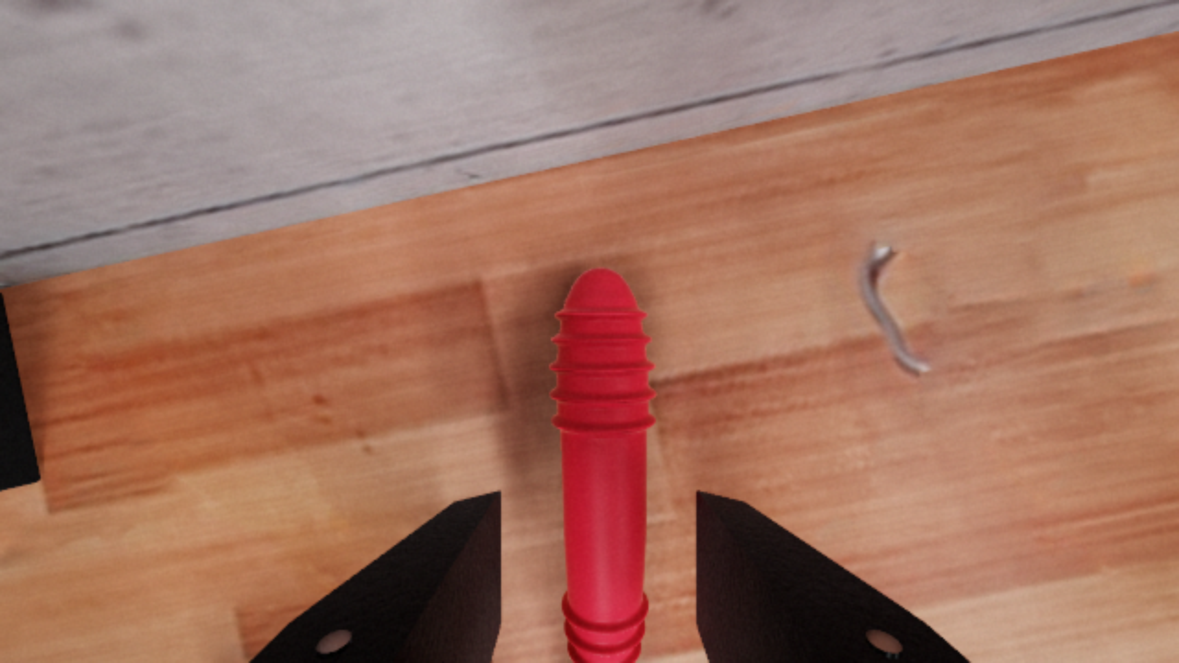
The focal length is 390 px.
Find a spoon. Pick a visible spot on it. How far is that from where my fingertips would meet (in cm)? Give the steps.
Where the fingertips would meet: pixel (598, 556), depth: about 7.2 cm
Spoon: pixel (595, 483), depth: about 7.1 cm
Ahead = object depth - fingertip depth = 7.1 - 7.2 = -0.1 cm
Right of the fingertips: about -0.1 cm
Down from the fingertips: about -1.4 cm
Distance = sqrt(ahead^2 + right^2 + down^2) = sqrt((-0.1)^2 + (-0.1)^2 + (-1.4)^2) = 1.4 cm
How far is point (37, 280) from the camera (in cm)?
9.3
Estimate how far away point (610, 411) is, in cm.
7.1
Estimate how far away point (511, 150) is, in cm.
7.9
